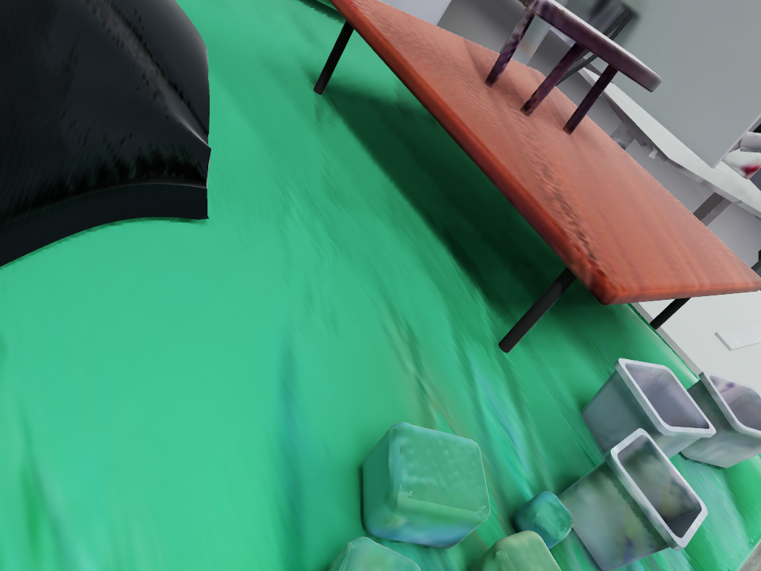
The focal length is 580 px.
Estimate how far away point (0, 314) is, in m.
0.203
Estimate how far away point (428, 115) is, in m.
0.627
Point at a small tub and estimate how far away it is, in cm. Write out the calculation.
Pixel: (621, 520)
Endpoints: (586, 547), (679, 472)
Apparent size = √((679 - 586)² + (547 - 472)²) = 119 px
Physical size ≈ 5.8 cm
Distance from the camera = focal length · physical size / apparent size = 580 · 5.8 / 119 = 28.3 cm
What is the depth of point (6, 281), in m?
0.214
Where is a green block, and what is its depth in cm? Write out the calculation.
Pixel: (432, 490)
Endpoints: (362, 474), (488, 496)
Apparent size = √((488 - 362)² + (496 - 474)²) = 128 px
Physical size ≈ 5.0 cm
Distance from the camera = focal length · physical size / apparent size = 580 · 5.0 / 128 = 22.7 cm
